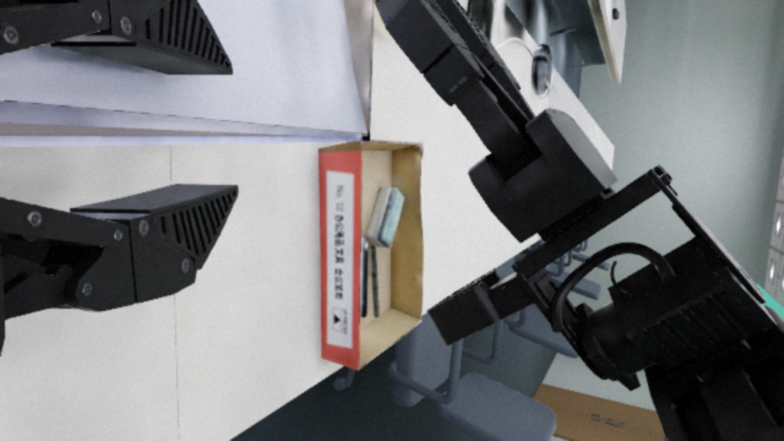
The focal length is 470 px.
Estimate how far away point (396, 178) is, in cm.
86.5
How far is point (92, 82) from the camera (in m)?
0.17
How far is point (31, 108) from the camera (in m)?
0.16
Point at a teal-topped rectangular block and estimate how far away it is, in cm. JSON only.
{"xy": [384, 228], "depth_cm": 79.4}
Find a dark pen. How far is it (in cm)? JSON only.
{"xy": [373, 270], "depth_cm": 82.7}
